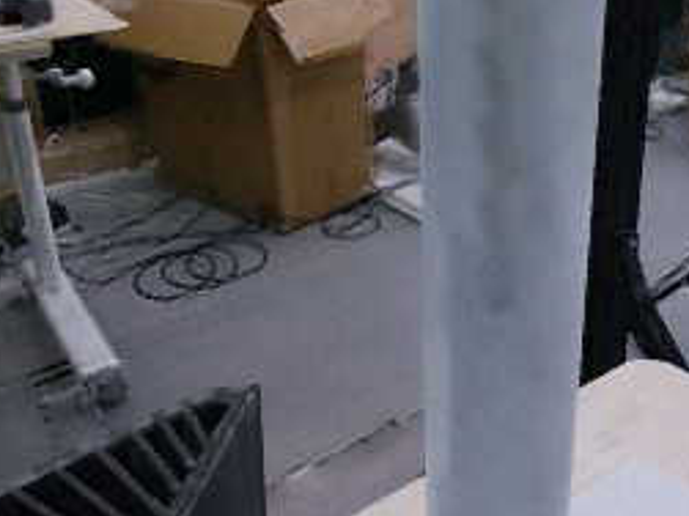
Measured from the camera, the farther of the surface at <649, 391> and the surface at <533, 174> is the surface at <649, 391>.
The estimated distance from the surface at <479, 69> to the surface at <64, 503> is 5.2 cm.
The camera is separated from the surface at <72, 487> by 8.0 cm.
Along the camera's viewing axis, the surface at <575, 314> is 10.2 cm out.
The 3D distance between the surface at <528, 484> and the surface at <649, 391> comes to 47.8 cm.
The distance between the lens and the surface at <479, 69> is 8.7 cm.
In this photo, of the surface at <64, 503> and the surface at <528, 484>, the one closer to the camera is the surface at <64, 503>.
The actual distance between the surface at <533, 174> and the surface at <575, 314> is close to 1.9 cm.
